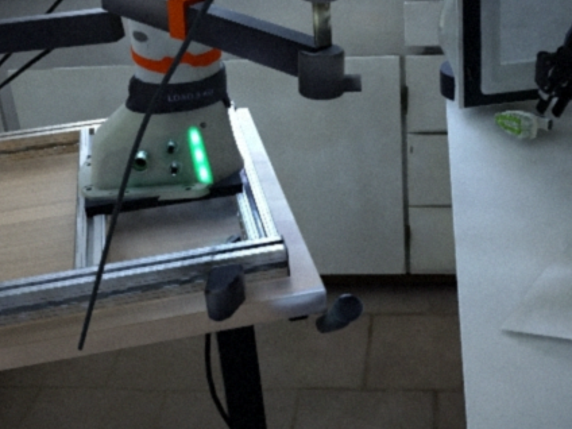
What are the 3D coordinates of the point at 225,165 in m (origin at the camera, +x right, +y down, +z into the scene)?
(-0.079, -0.065, 1.224)

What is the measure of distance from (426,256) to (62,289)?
59.90 inches

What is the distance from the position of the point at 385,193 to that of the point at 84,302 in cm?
140.2

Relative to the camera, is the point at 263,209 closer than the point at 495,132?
Yes

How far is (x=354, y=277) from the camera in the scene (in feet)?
8.46

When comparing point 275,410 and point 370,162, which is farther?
point 370,162

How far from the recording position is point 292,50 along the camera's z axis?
2.080 ft

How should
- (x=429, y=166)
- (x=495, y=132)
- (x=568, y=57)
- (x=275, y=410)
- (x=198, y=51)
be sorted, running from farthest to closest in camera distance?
(x=429, y=166) > (x=275, y=410) > (x=495, y=132) > (x=568, y=57) > (x=198, y=51)

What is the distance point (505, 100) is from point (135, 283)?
0.84m

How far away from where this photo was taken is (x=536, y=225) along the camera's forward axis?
49.60 inches

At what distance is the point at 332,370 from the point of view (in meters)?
2.24

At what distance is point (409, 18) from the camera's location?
84.28 inches

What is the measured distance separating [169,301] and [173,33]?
43.8 cm

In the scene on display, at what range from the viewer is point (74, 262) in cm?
108.6

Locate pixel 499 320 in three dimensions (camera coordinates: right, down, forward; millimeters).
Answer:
(248, 123, 1072)

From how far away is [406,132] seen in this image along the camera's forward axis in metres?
2.29

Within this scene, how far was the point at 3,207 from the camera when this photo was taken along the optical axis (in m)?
1.32
